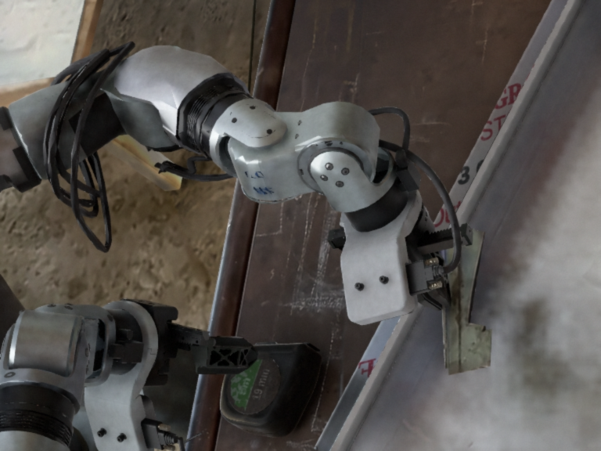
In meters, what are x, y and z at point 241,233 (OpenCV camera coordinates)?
(-0.054, 0.008, 1.546)

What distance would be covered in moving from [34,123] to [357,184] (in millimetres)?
268

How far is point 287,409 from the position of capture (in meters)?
1.404

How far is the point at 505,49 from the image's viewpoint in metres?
1.475

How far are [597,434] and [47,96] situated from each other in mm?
496

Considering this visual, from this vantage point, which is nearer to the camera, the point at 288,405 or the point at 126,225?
the point at 288,405

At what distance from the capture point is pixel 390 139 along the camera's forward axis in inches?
59.03

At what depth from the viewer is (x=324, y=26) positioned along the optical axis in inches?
62.76

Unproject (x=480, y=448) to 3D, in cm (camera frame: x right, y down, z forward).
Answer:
(14.1, 17.5, 132.7)

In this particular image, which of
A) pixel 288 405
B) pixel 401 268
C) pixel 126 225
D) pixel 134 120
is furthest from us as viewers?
pixel 126 225

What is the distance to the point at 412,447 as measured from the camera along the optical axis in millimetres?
1358

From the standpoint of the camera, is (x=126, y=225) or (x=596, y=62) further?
(x=126, y=225)

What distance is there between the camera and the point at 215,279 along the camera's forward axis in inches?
99.94

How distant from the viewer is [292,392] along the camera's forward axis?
1.403 m

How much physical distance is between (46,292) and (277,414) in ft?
4.526

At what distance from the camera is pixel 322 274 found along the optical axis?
1477 millimetres

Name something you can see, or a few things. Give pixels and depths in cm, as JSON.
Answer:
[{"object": "black tape measure", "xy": [287, 391], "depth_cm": 140.1}]

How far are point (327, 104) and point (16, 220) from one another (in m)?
1.692
